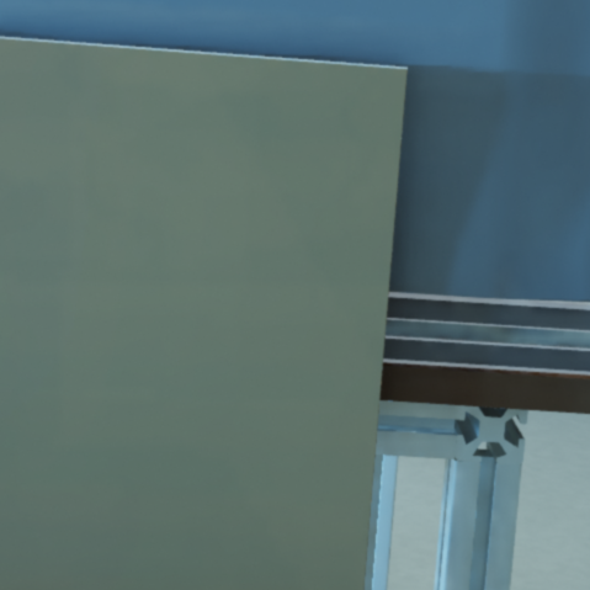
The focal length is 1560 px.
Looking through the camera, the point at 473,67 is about 0.79 m away.
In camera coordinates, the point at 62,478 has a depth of 0.79 m.
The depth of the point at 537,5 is 0.79 m.
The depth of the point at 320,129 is 0.76 m.
